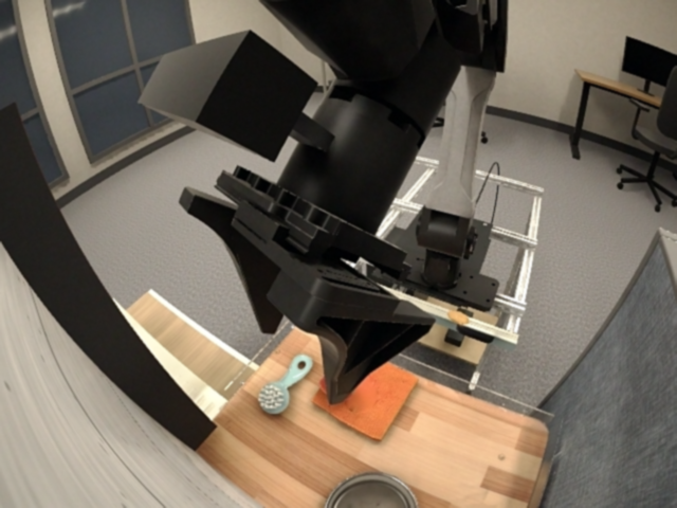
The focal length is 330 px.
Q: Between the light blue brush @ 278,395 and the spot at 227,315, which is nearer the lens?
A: The light blue brush @ 278,395
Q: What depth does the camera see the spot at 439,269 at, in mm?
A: 498 mm
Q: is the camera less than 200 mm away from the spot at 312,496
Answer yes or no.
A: No
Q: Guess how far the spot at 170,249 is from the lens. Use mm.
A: 1697 mm
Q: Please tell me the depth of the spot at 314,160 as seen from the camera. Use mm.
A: 142 mm
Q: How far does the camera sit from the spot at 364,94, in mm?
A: 141 mm
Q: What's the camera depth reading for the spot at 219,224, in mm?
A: 178 mm
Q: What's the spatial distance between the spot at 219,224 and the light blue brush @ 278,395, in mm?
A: 292 mm
